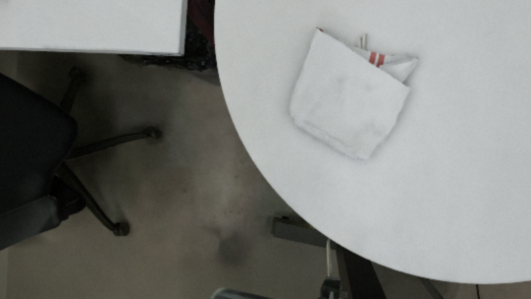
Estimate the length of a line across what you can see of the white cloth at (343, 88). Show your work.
Actual size ~ 17.7 cm
Edges: (301, 69), (398, 113)
Size in pixels = sqrt((398 - 301)**2 + (113 - 69)**2) = 107 px
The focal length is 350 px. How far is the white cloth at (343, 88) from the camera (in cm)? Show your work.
Depth = focal length * actual size / size in pixels = 350 * 17.7 / 107 = 57.9 cm
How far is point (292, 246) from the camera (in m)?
1.39
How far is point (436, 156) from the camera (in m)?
0.60
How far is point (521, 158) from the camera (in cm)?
58.8
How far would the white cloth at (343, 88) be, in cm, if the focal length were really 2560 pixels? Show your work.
Depth = focal length * actual size / size in pixels = 2560 * 17.7 / 107 = 423.5 cm
